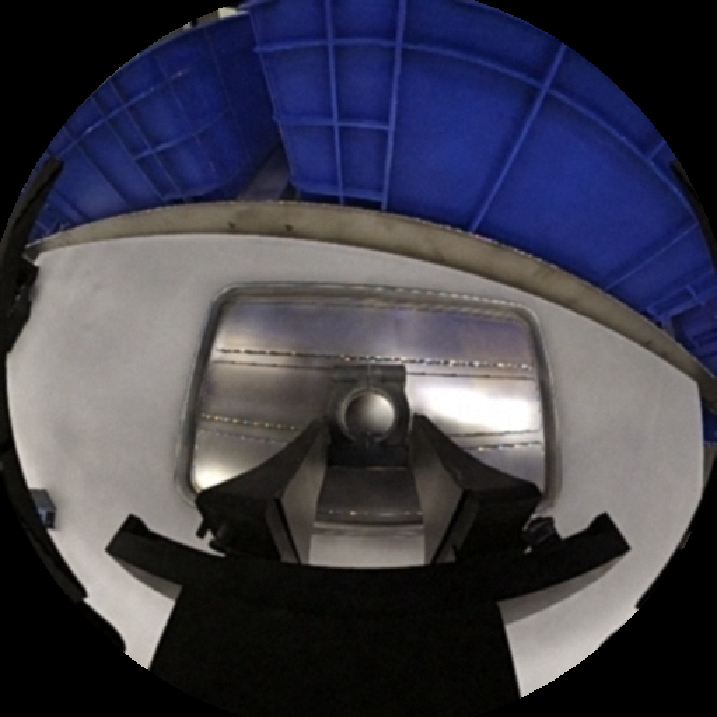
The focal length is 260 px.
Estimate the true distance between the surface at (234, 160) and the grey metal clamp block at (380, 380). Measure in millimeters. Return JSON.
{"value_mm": 208}
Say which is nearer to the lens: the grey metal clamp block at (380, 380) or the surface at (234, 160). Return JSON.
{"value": "grey metal clamp block at (380, 380)"}
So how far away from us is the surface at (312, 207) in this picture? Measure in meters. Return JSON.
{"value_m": 0.164}
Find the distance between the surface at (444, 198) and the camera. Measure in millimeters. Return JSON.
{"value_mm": 140}
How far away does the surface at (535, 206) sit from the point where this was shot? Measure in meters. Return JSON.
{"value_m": 0.117}
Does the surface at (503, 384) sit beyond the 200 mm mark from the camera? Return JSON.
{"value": false}
